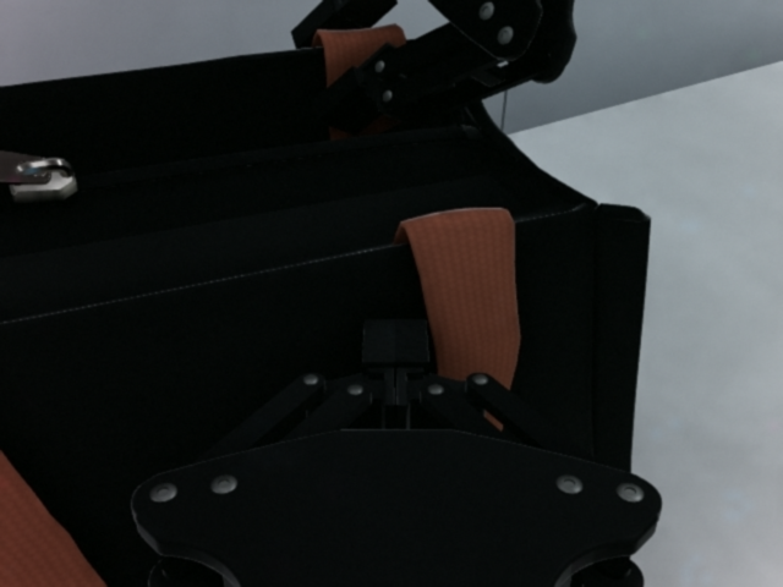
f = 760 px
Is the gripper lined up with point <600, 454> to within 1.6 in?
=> no
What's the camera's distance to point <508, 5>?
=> 7.7 in
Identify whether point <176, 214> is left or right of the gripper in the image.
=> left
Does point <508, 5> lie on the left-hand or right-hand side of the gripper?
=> right
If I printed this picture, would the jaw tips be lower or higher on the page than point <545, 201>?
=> lower
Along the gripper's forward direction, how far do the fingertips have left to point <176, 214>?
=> 0.4 in
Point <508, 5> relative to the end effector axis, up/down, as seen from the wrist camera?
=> 3.0 in up
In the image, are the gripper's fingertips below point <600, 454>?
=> no
